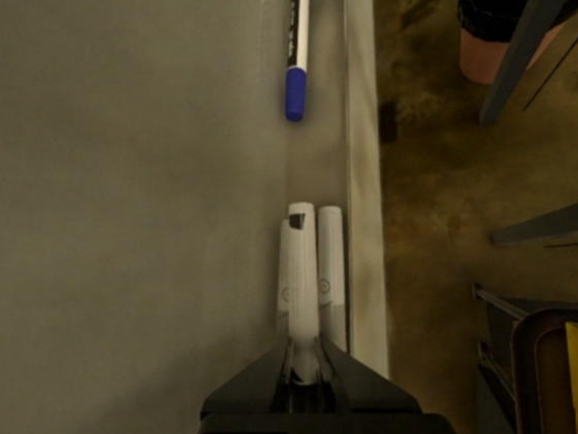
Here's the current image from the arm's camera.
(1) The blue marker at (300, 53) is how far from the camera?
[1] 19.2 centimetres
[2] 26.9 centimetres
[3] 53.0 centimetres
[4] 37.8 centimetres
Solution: [1]
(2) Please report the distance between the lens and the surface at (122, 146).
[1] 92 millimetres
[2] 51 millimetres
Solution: [1]
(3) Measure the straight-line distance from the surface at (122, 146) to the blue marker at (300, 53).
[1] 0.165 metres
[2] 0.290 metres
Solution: [1]
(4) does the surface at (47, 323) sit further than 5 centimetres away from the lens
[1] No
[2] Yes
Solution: [2]
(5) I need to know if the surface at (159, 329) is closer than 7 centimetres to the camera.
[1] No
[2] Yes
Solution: [1]
